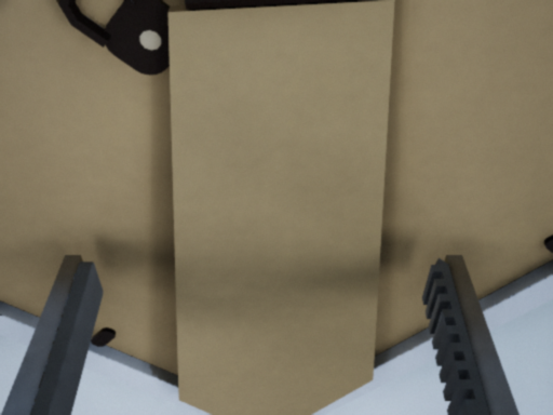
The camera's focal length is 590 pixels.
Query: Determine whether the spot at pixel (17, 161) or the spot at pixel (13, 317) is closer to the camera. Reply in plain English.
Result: That would be the spot at pixel (17, 161).
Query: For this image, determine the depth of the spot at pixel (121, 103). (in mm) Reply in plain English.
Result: Its depth is about 112 mm.
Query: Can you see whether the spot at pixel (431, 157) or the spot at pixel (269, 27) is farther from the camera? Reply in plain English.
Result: It would be the spot at pixel (431, 157).
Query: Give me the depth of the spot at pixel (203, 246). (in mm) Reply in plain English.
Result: About 132 mm from the camera.
